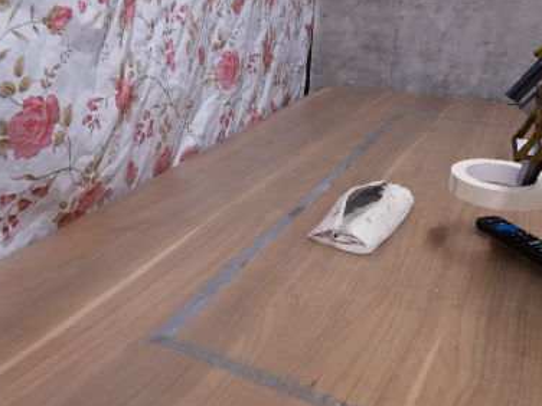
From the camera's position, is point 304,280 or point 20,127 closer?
point 20,127

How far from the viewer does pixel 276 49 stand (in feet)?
4.763

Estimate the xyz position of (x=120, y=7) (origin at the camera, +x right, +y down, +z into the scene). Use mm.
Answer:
(-211, -274, 826)

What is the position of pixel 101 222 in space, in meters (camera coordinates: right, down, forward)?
(-0.249, 0.029, 0.879)

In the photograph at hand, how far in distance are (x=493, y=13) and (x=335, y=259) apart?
1037 millimetres

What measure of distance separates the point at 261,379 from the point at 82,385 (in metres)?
0.166

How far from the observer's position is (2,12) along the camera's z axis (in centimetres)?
62.0

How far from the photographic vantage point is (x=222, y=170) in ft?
3.611

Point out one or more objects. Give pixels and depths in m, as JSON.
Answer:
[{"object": "black tv remote", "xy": [529, 242], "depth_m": 0.841}, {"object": "cream tape roll", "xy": [513, 196], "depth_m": 0.762}, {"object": "white pencil case", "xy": [366, 228], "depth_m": 0.838}]

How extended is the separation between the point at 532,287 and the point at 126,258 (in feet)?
1.612

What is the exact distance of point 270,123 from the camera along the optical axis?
1.399m

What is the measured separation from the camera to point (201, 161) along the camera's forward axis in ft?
3.736

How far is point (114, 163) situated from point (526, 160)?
0.558 meters

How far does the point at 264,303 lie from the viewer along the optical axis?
2.324 ft

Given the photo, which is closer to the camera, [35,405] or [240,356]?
[35,405]

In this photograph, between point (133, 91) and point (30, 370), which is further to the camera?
point (133, 91)

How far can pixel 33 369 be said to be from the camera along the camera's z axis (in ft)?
1.882

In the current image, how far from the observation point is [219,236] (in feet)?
2.808
